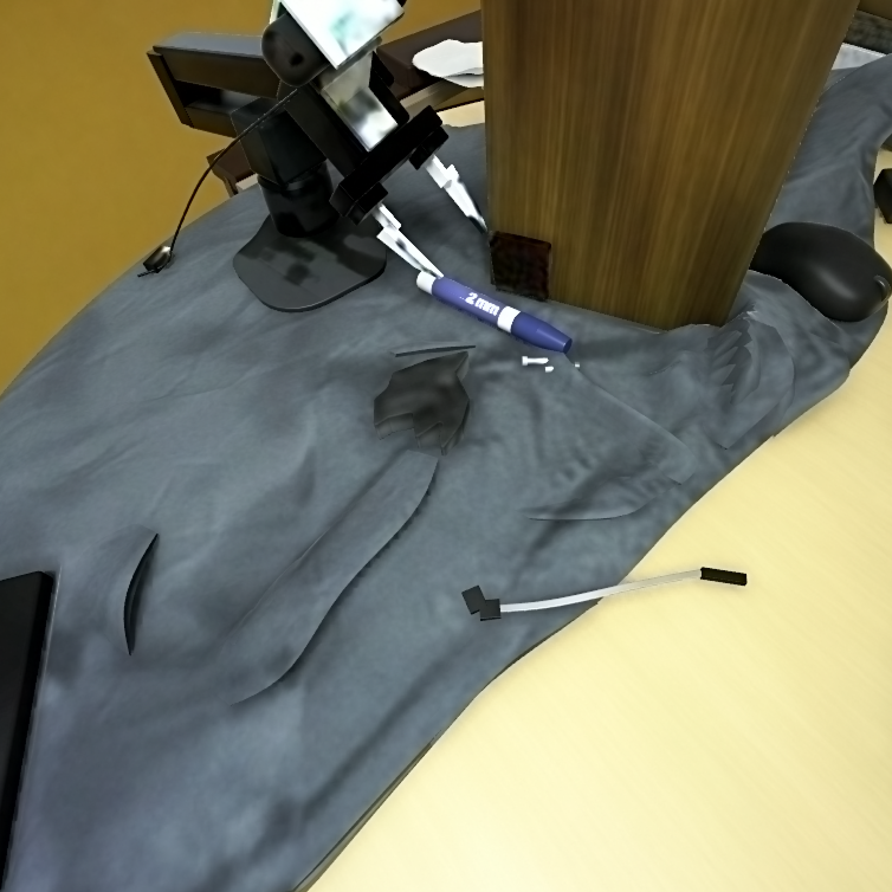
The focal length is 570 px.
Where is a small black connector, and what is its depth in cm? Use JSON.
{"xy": [474, 605], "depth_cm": 29.4}
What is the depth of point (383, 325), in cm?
42.4
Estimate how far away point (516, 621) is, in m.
0.286
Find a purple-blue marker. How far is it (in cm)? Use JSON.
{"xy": [440, 288], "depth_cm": 42.5}
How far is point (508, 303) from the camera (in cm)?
42.6
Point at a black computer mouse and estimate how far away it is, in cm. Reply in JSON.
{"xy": [841, 278], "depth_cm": 37.3}
